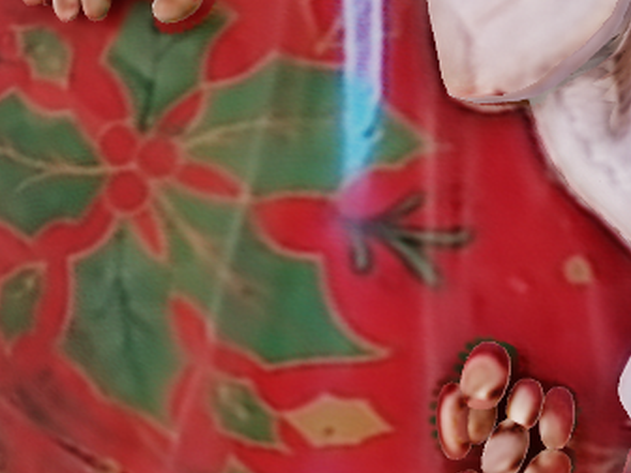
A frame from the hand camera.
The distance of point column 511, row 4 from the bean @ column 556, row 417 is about 2.6 inches.
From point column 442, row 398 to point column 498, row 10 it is 2.4 inches.
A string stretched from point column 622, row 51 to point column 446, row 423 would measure 2.7 inches.
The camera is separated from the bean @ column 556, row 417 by 3.6 inches.
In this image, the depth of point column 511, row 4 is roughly 3.5 inches.
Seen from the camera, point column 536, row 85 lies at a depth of 3.6 inches.
